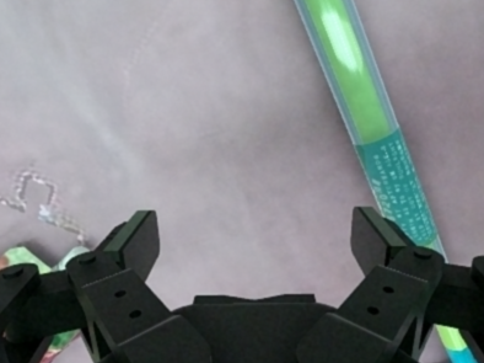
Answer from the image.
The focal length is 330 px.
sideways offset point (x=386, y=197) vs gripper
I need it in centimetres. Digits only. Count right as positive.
8.4
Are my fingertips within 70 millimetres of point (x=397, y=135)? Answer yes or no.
no
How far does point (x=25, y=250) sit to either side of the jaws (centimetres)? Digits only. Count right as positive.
-16.7
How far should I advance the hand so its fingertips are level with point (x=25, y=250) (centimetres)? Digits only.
7.6
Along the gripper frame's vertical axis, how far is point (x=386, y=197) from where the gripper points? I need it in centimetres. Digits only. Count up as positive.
-1.0
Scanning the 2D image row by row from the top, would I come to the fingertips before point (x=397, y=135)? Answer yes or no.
no
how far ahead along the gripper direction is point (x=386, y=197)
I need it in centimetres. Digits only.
5.9
